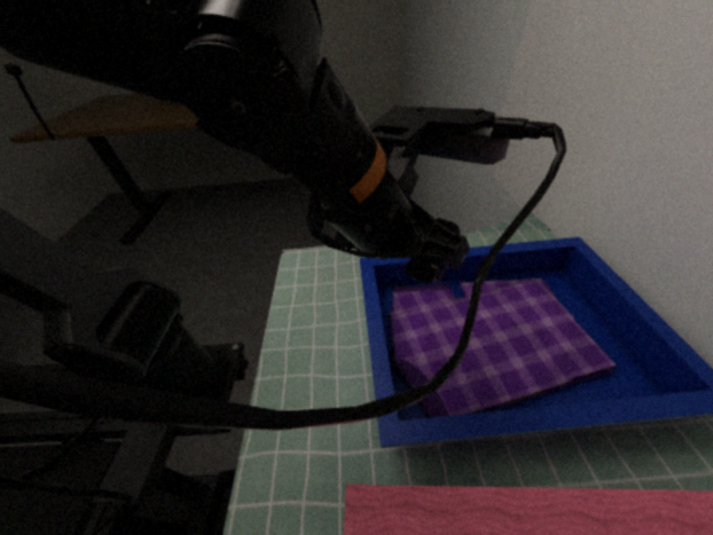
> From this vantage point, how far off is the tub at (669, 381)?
0.352 meters
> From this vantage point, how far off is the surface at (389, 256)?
0.159 meters
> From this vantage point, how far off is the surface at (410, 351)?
0.412 meters
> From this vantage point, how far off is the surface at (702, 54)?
0.332 meters
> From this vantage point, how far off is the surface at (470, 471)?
0.322 meters
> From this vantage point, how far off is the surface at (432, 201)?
1.533 meters
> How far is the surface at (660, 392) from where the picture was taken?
0.363 meters
